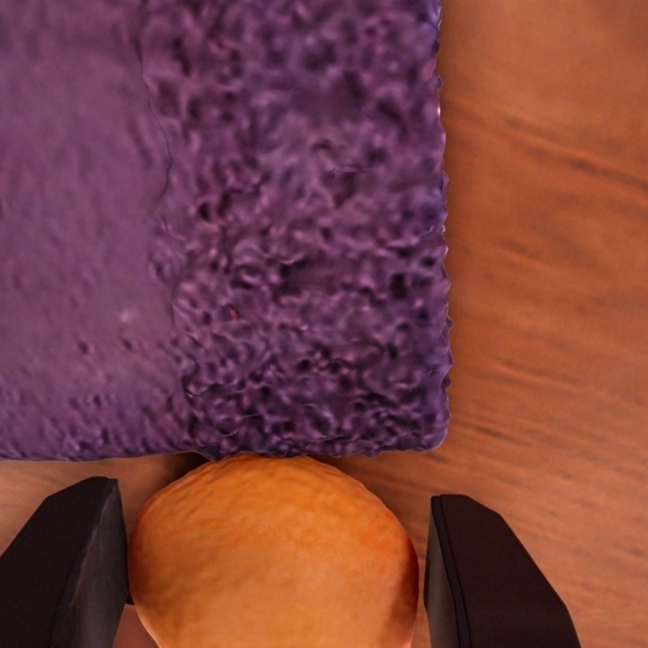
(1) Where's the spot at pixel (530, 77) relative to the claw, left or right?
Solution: Right.
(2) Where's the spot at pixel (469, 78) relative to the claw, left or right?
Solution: Right.
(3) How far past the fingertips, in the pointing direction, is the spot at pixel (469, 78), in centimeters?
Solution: 1.9cm.
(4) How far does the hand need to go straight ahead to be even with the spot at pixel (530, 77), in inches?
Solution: 0.7in.
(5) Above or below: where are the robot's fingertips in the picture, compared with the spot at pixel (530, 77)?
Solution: Below.
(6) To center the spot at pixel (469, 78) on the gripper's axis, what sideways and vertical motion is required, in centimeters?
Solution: Right 3.1cm; up 7.8cm.
